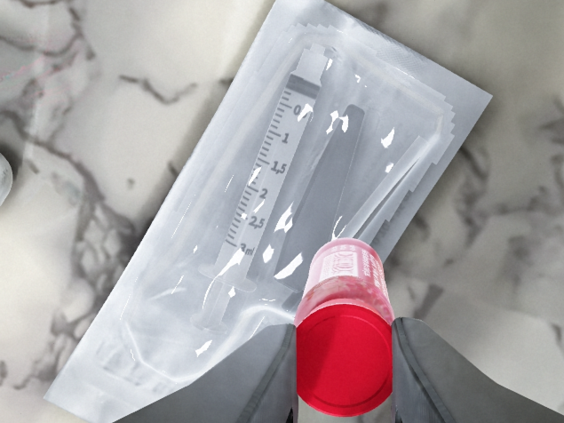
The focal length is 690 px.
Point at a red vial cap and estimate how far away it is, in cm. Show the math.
Location: (342, 363)
Edges: (344, 298), (344, 416)
Size in the image = 416 − 298 = 118 px
True size ≈ 1.8 cm
Depth = focal length × true size / size in the image = 690 × 1.8 / 118 = 10.5 cm
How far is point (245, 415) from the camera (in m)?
0.07
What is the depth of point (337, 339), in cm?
10.9
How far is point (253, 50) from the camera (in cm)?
20.4
